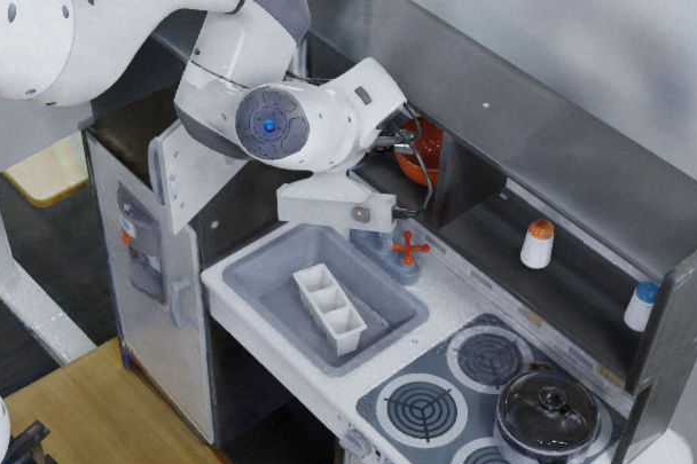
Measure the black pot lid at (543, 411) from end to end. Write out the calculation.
True span ≈ 12.2 cm
Edges: (498, 411), (599, 411)
Apparent span = 599 − 498 = 101 px
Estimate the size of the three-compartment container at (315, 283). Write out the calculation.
True span ≈ 13.8 cm
Edges: (305, 269), (356, 348)
Apparent span = √((356 − 305)² + (348 − 269)²) = 94 px
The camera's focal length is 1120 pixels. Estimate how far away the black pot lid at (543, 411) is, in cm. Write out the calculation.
Depth = focal length × true span / apparent span = 1120 × 12.2 / 101 = 135.3 cm
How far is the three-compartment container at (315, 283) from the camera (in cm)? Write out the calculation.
Depth = focal length × true span / apparent span = 1120 × 13.8 / 94 = 164.4 cm
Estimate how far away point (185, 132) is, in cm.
126.3
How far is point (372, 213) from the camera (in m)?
1.202
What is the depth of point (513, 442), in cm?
133.8
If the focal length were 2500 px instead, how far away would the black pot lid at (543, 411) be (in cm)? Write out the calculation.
Depth = focal length × true span / apparent span = 2500 × 12.2 / 101 = 302.0 cm
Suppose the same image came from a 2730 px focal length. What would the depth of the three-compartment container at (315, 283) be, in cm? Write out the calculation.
Depth = focal length × true span / apparent span = 2730 × 13.8 / 94 = 400.8 cm
